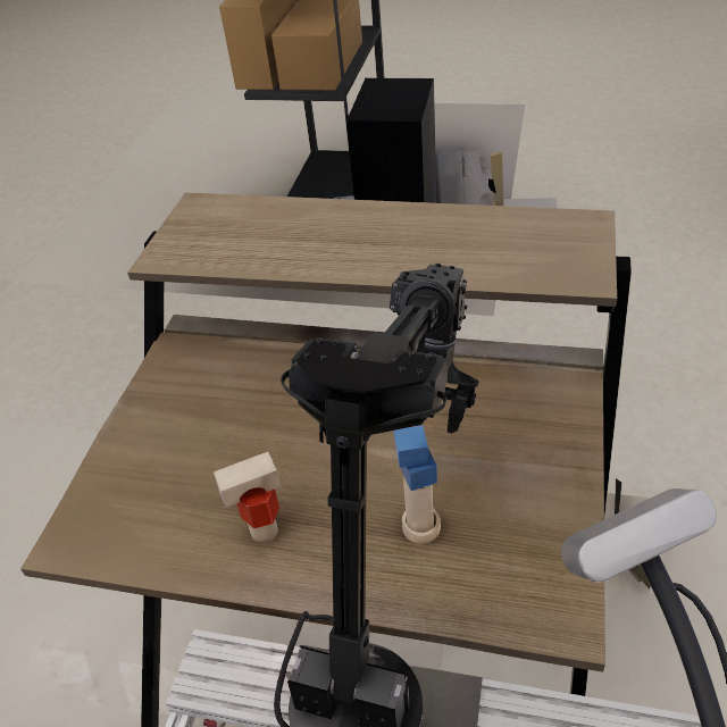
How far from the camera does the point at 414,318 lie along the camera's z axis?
64.4cm

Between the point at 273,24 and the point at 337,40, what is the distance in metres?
0.248

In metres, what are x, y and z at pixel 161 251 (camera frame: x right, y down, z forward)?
(-0.284, -0.158, 1.088)

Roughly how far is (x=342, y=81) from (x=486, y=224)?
129.3 centimetres

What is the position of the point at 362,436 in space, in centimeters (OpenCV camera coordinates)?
(0.0, 4.8, 50.8)

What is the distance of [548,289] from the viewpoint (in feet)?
3.130

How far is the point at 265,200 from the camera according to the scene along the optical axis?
3.829ft

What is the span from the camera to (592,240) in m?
1.022

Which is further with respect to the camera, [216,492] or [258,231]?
[258,231]

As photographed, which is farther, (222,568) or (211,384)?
(211,384)

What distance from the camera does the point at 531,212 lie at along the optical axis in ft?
3.549

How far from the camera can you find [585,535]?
43.9 cm

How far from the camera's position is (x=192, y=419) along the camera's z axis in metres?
1.029

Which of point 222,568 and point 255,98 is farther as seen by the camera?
point 255,98

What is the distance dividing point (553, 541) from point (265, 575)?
0.318 meters

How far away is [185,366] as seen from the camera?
1.109 metres

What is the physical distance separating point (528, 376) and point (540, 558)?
0.282 metres
